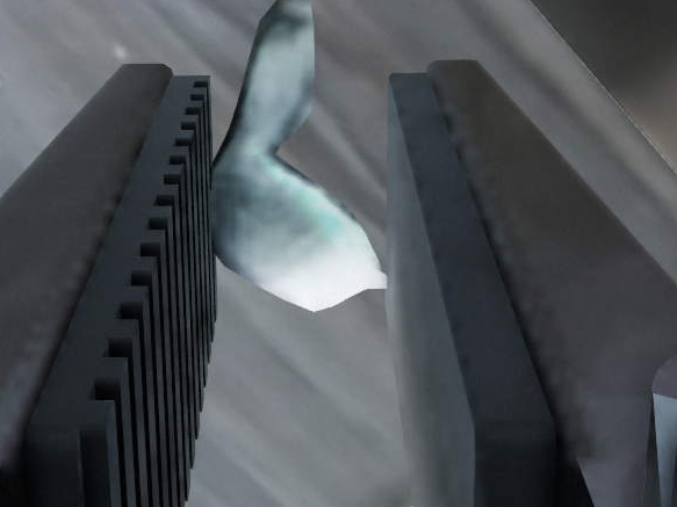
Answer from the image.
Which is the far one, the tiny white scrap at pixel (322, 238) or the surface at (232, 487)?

I think the surface at (232, 487).

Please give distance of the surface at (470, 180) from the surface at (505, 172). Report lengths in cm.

They're about 0.2 centimeters apart.

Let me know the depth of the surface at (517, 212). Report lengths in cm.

Approximately 7.5 centimeters.

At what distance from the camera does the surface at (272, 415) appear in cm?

27.7 centimeters from the camera.

